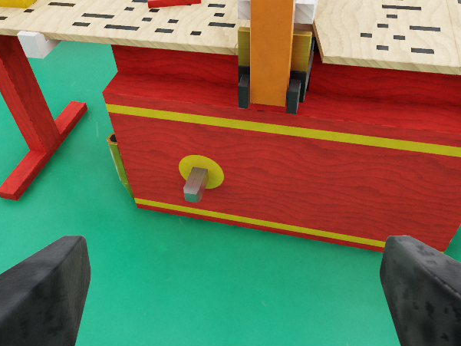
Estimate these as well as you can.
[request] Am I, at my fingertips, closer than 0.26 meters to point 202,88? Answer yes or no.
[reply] yes
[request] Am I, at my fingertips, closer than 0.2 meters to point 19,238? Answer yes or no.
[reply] no
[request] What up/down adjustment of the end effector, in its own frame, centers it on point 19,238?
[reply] 0.120 meters down
